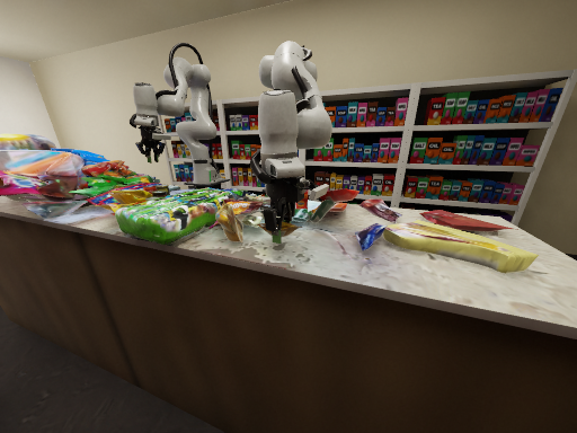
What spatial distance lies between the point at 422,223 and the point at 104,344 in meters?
1.624

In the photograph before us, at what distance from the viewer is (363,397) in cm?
58.5

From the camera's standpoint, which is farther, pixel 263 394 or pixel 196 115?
pixel 196 115

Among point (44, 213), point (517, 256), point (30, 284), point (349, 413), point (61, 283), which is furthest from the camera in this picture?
point (30, 284)

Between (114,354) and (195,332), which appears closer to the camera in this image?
(195,332)

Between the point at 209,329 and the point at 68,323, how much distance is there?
1102 mm

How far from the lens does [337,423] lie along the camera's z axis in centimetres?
66.2

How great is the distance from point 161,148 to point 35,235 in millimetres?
681

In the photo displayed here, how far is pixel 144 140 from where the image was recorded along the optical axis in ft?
3.303

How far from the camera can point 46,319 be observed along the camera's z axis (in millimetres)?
1286

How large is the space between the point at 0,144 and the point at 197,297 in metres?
1.506

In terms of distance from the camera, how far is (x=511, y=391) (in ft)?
1.423

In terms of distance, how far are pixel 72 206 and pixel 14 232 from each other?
0.488 metres

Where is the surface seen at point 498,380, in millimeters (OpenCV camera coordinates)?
(446, 348, 435)

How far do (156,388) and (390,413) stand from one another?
1143 millimetres

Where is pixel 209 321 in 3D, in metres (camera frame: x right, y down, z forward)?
(-0.277, 0.367, 0.715)

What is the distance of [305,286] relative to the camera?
1.718ft

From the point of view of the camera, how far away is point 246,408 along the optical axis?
2.708 ft

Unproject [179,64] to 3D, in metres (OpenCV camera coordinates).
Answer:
(-0.599, -0.834, 1.129)

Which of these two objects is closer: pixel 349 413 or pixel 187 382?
pixel 349 413

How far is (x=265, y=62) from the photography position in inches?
28.94

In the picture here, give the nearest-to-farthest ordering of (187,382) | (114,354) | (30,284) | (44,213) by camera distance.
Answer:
(44,213) < (187,382) < (114,354) < (30,284)

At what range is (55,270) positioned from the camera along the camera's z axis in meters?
0.997
